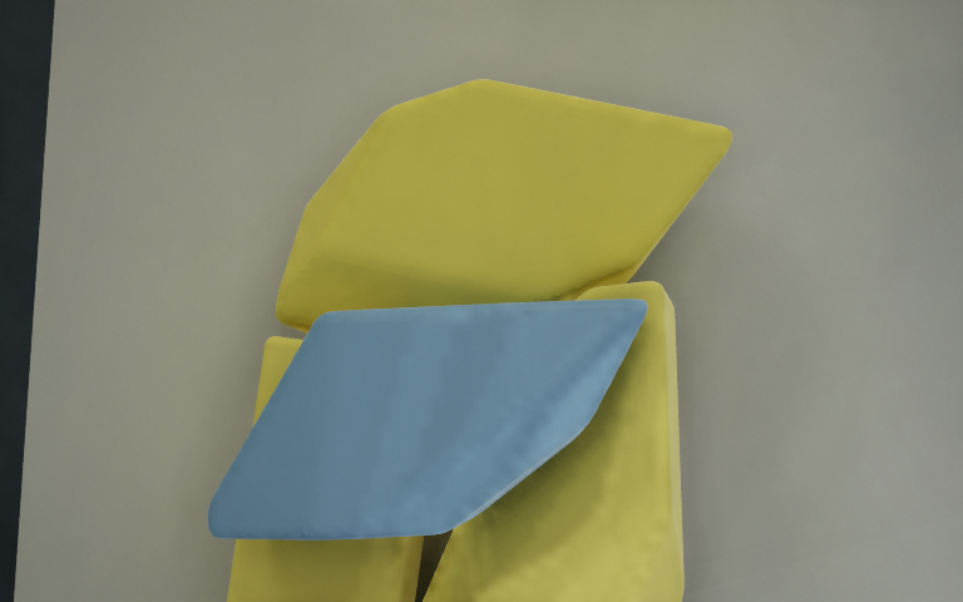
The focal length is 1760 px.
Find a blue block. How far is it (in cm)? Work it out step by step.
Position in the image: (334, 423)
Endpoints: (423, 307), (433, 534)
Apparent span = sqrt((433 - 423)**2 + (534 - 307)**2) = 227 px
True span ~ 5.7 cm
Distance from the camera = focal length * true span / apparent span = 1760 * 5.7 / 227 = 44.2 cm
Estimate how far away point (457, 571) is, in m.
0.497
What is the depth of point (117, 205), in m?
0.573
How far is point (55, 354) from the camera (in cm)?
57.1
